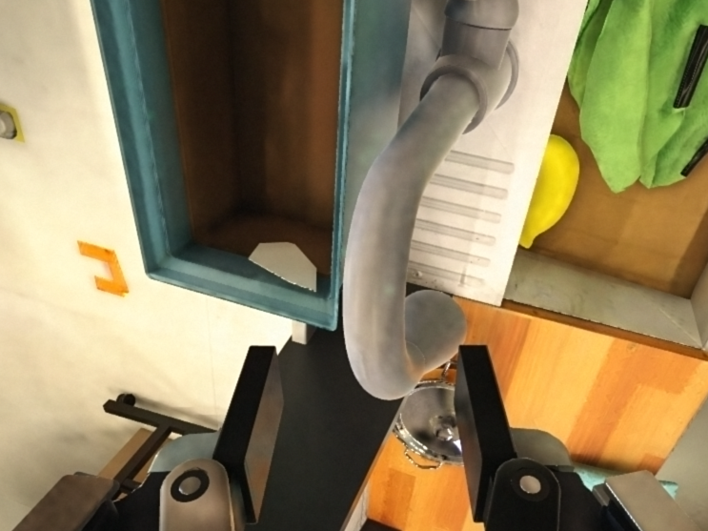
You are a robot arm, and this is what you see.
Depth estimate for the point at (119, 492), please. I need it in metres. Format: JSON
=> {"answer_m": 1.422}
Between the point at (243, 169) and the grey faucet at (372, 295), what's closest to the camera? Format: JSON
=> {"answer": "grey faucet at (372, 295)"}
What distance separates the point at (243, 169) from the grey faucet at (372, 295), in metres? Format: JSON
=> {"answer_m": 0.154}
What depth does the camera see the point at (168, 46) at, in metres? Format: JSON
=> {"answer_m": 0.224}
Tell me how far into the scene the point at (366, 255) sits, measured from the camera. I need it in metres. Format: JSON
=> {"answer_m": 0.159}
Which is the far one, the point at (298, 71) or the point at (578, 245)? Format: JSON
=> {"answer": "point at (578, 245)"}
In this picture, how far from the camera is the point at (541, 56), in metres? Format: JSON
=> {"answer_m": 0.304}
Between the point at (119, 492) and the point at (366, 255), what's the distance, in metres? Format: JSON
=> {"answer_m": 1.532}
